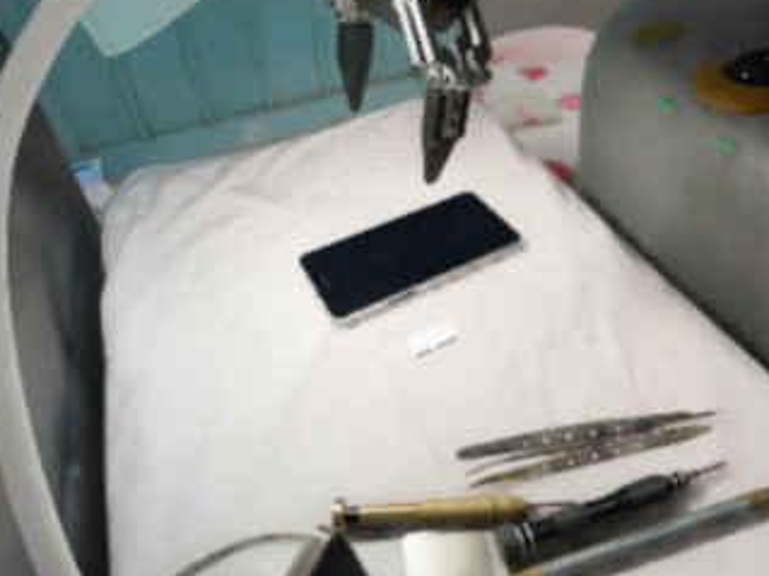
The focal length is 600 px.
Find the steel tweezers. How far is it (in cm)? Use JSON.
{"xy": [586, 451], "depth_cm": 30.7}
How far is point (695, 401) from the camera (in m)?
0.332
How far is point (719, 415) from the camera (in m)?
0.324
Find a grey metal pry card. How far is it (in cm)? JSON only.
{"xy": [435, 569], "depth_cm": 27.2}
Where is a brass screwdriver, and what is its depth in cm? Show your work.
Location: (386, 514)
Edges: (333, 514), (527, 511)
Span in the image = √((527 − 333)² + (514 − 511)²) = 194 px
Physical span ≈ 9.2 cm
Depth = focal length × physical span / span in the image = 600 × 9.2 / 194 = 28.5 cm
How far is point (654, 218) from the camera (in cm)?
47.1
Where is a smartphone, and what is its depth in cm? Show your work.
Location: (420, 239)
Edges: (315, 291), (494, 212)
Span in the image = √((494 − 315)² + (291 − 212)²) = 196 px
Physical span ≈ 15.0 cm
Depth = focal length × physical span / span in the image = 600 × 15.0 / 196 = 45.9 cm
